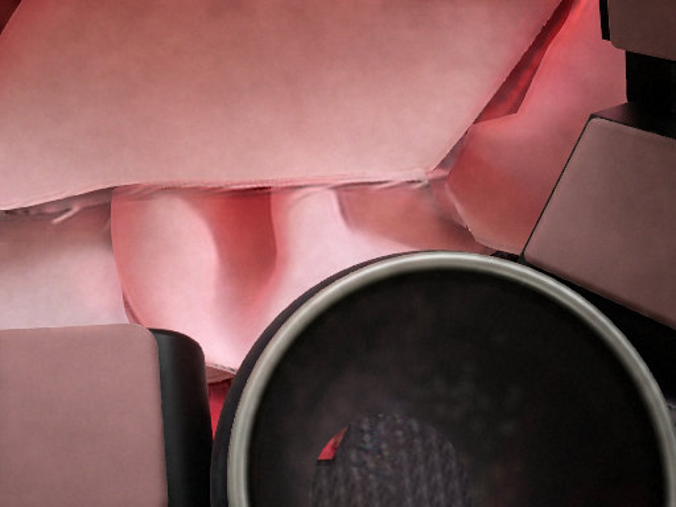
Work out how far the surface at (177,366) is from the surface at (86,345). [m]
about 0.01 m
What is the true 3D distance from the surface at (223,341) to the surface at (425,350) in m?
about 0.13 m
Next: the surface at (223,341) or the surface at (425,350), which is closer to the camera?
the surface at (425,350)
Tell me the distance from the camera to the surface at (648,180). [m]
about 0.08 m
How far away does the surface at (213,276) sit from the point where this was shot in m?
about 0.22 m
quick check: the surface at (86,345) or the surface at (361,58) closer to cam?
the surface at (86,345)
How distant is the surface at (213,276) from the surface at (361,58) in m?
about 0.08 m
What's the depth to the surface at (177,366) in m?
about 0.08 m
